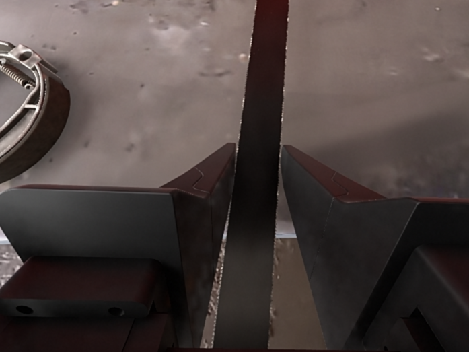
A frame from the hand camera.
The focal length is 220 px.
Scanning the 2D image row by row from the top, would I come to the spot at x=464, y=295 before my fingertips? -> No.
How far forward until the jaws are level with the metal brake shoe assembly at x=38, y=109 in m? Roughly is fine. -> 0.05 m forward.
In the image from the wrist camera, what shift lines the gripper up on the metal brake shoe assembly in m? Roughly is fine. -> Correction is 0.15 m left and 0.01 m up.
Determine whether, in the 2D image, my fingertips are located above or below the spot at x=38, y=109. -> The fingertips appear below the spot at x=38, y=109 in the 2D image.
